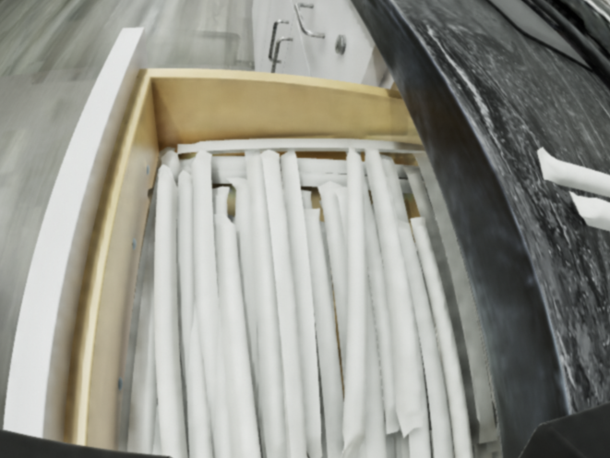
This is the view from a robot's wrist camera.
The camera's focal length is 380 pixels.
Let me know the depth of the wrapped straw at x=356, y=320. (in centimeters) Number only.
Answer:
22
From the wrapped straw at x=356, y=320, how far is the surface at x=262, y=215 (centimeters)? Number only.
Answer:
10
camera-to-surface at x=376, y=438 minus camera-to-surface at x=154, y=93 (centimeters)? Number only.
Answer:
-6
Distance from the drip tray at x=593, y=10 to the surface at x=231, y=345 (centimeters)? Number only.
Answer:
52
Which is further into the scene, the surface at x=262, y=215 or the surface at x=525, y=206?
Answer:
surface at x=262, y=215
